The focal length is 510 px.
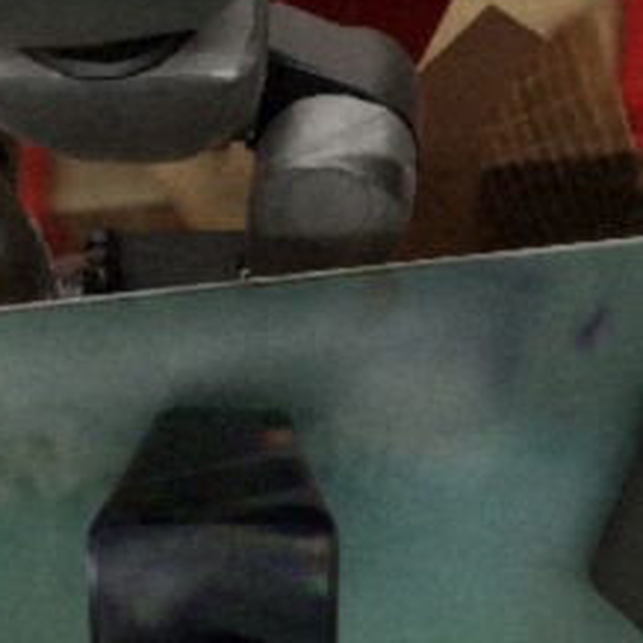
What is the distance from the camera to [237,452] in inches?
5.57

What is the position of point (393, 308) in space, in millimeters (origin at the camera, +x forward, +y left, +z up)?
(204, -24, 4)

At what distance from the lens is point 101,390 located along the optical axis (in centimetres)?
18.7

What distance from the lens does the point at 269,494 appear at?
116 mm

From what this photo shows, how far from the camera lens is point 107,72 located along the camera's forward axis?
0.609 feet

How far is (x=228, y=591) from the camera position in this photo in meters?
0.107

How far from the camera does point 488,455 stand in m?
0.216

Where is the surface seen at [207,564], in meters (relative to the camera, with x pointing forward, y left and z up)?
(0.106, 0.026, -0.053)

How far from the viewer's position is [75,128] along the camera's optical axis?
0.207 m

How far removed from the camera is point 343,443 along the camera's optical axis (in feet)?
0.674

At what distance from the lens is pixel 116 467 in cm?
19.0

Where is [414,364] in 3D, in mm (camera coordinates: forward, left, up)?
(207, -32, -18)

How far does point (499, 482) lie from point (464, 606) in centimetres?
5.5
